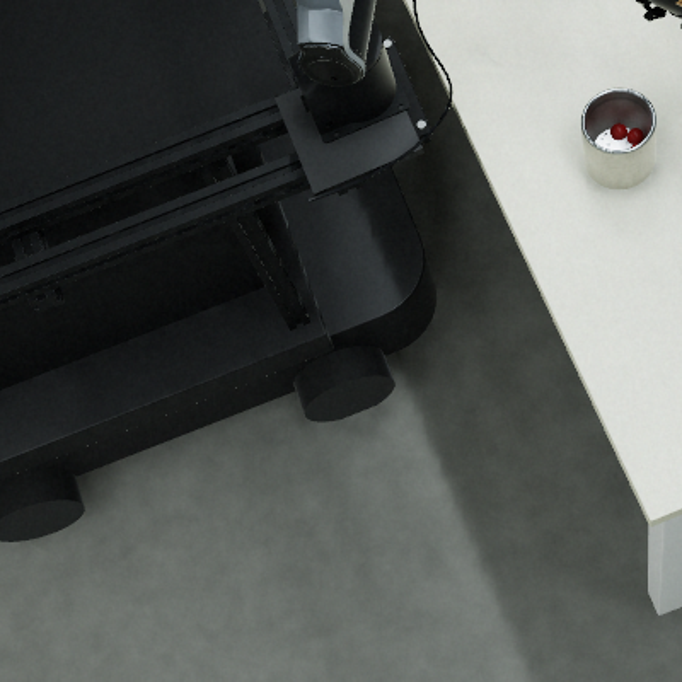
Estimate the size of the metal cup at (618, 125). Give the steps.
Real span ≈ 10.1 cm
Edges: (618, 87), (618, 189)
Span in pixels = 189 − 87 = 102 px
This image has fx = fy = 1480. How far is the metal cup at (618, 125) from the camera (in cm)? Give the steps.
Distance = focal length × real span ÷ span in pixels = 1480 × 10.1 ÷ 102 = 146.5 cm
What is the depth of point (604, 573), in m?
2.085
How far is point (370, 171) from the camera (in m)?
1.465
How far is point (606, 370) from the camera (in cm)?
140.2
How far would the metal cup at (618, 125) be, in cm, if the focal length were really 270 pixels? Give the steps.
Distance = focal length × real span ÷ span in pixels = 270 × 10.1 ÷ 102 = 26.7 cm
